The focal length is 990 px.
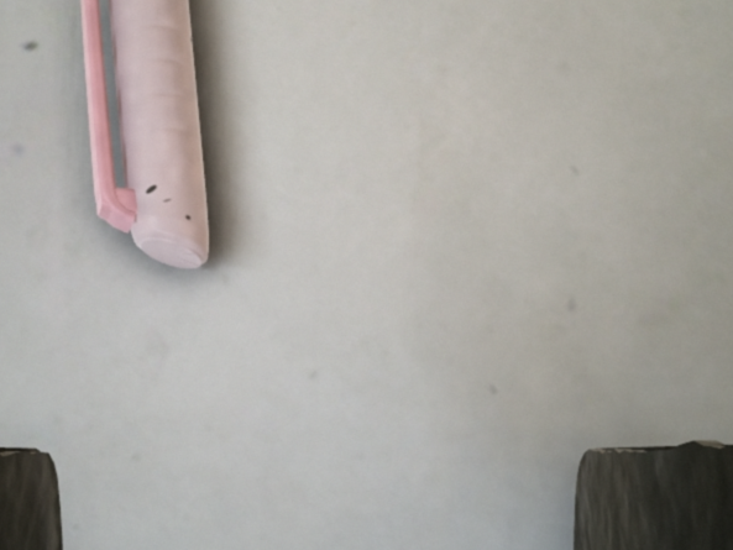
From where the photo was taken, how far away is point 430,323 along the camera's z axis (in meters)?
0.161

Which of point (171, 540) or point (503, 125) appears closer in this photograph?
point (171, 540)

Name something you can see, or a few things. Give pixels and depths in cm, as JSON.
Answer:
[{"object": "pink pen cap", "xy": [158, 10], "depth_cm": 16.1}]

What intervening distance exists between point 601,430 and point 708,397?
1.8 cm

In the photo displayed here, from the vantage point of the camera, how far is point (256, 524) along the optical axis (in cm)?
15.2

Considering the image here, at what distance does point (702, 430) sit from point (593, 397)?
18mm

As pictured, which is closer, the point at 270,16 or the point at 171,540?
the point at 171,540

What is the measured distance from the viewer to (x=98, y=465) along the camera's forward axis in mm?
154

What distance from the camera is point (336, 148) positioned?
169 mm

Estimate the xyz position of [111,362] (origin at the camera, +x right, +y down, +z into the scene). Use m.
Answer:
(-0.041, 0.014, 0.158)

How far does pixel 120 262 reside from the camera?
0.534 ft

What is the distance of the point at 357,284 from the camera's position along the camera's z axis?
16.3 centimetres

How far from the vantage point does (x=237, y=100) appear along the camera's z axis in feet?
0.562

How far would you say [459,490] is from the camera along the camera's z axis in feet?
0.504

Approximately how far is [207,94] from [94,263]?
35 millimetres

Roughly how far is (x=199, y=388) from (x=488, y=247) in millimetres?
53

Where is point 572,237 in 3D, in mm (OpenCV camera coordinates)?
(35, -6, 166)
